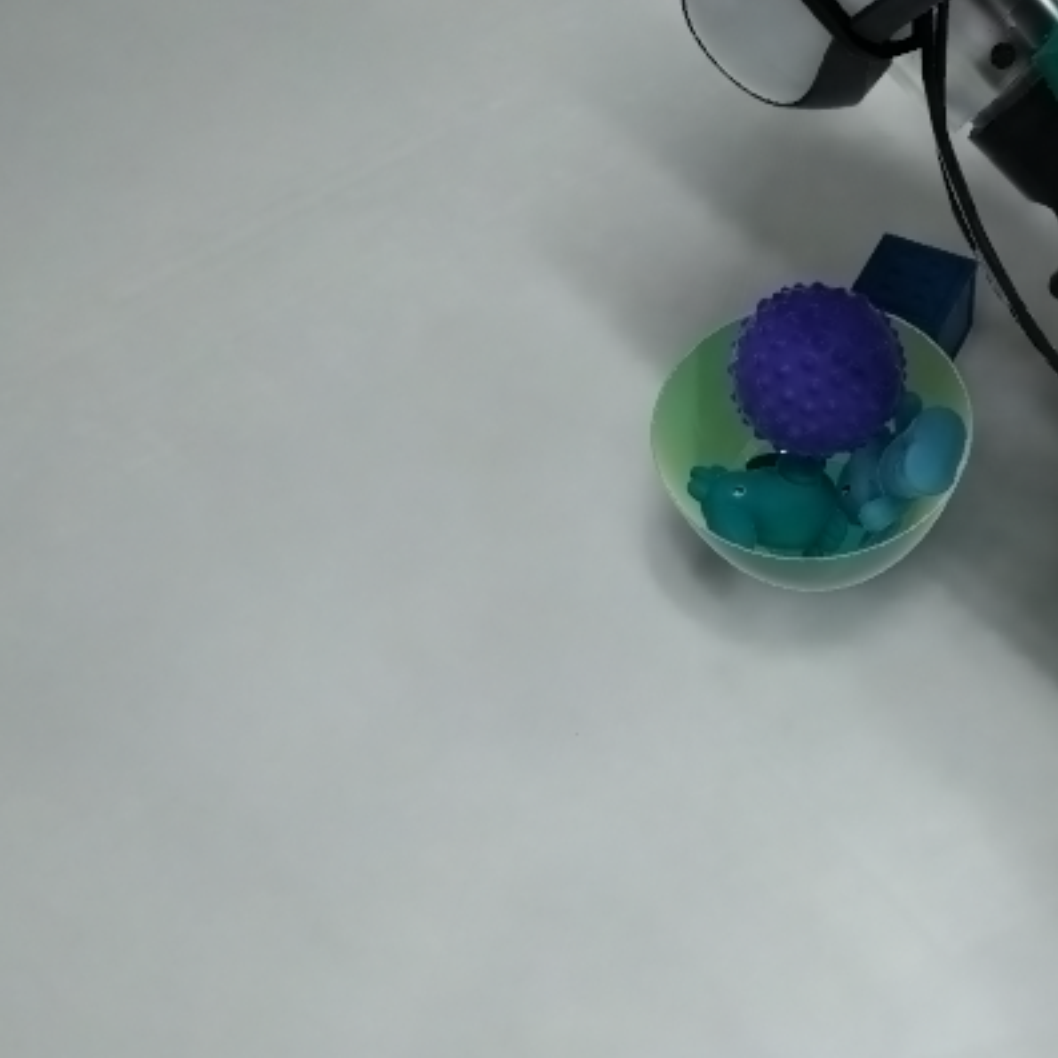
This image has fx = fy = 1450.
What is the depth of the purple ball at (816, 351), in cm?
67.2
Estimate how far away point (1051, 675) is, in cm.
69.9
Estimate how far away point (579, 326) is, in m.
0.836
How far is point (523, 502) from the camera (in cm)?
77.8
